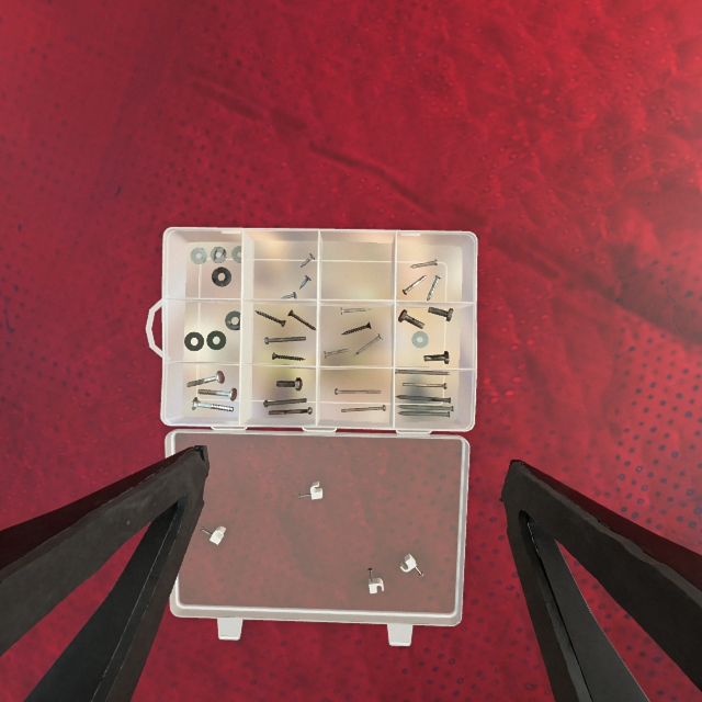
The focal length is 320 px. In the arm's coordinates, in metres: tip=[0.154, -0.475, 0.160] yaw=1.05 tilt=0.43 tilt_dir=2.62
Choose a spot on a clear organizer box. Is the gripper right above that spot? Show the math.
Clear organizer box: at (286, 545)
Spot straight below the gripper: (355, 394)
Gap right in the picture ~ -0.051 m
Gap up in the picture ~ -0.127 m
Picture right, in the arm's axes = (cos(yaw), sin(yaw)) = (cos(1.05), sin(1.05)) = (0.498, 0.867)
Picture up, in the arm's axes = (-sin(yaw), cos(yaw)) = (-0.867, 0.498)
Move = gap right * picture right + gap up * picture up = -0.051 * (0.498, 0.867) + (-0.127) * (-0.867, 0.498) = (0.085, -0.107) m
New position = tip + move = (0.154, -0.475) + (0.085, -0.107) = (0.239, -0.582) m
Distance to move = sqrt(0.085**2 + (-0.107)**2) = 0.137 m
Lined up (within 0.02 m)? 0.137 >= 0.02, so no
